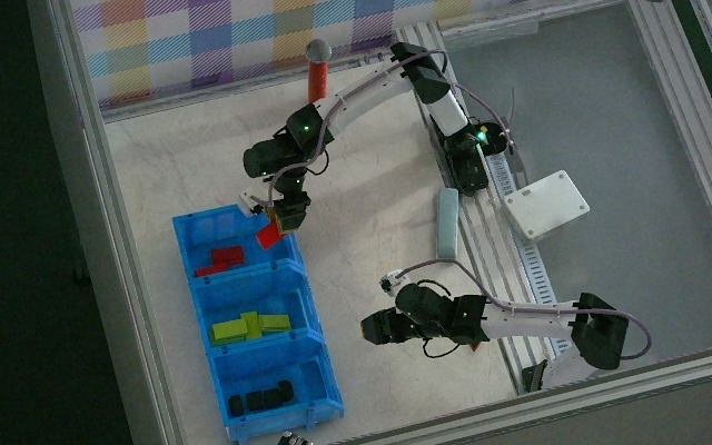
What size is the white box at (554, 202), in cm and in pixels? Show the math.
Actual size ≈ 15.2 cm
Opposite edges: (511, 223), (578, 191)
Size in pixels = sqrt((578 - 511)^2 + (223 - 191)^2) = 74 px
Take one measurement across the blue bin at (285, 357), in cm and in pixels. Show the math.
Actual size ≈ 23.7 cm
Opposite edges: (217, 401), (334, 375)
Size in pixels = sqrt((334 - 217)^2 + (401 - 375)^2) = 120 px
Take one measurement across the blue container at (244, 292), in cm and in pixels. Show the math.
Actual size ≈ 23.6 cm
Opposite edges: (198, 324), (313, 300)
Size in pixels = sqrt((313 - 198)^2 + (324 - 300)^2) = 117 px
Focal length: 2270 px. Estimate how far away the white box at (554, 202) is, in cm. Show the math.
Depth = focal length * actual size / size in pixels = 2270 * 15.2 / 74 = 466.3 cm
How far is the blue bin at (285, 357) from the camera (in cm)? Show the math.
Depth = focal length * actual size / size in pixels = 2270 * 23.7 / 120 = 448.3 cm
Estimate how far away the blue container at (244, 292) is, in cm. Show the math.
Depth = focal length * actual size / size in pixels = 2270 * 23.6 / 117 = 457.9 cm
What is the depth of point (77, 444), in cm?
515.7
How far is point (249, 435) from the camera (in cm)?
434.9
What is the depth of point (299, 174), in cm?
434.3
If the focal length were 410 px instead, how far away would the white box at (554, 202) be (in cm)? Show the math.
Depth = focal length * actual size / size in pixels = 410 * 15.2 / 74 = 84.2 cm
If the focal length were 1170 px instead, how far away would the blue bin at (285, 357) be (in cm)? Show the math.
Depth = focal length * actual size / size in pixels = 1170 * 23.7 / 120 = 231.1 cm
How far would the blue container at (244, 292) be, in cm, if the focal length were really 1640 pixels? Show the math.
Depth = focal length * actual size / size in pixels = 1640 * 23.6 / 117 = 330.8 cm
